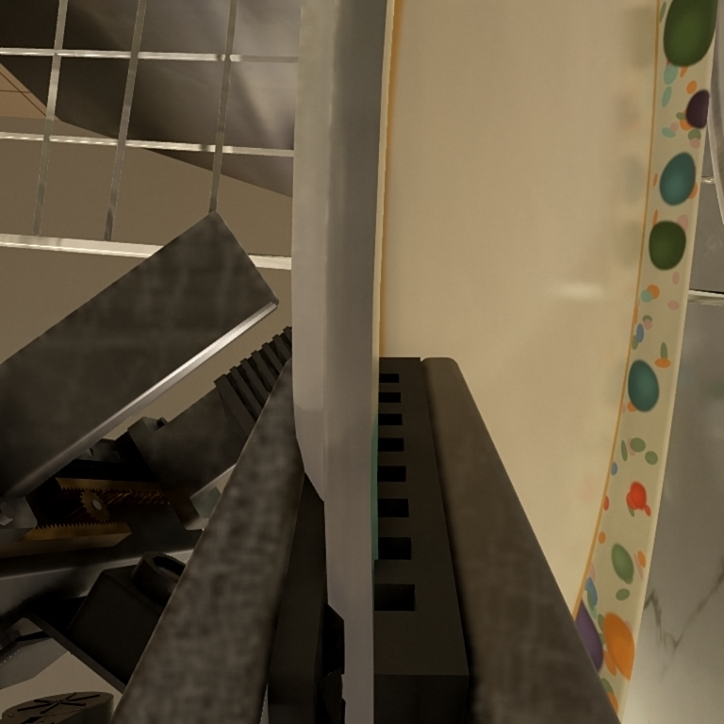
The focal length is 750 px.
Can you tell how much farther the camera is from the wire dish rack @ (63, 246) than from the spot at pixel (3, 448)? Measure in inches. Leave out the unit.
9.9
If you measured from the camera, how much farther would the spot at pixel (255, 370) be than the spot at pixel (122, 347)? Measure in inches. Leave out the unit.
3.1
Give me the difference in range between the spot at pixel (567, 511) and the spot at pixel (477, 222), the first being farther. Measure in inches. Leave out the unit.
3.6
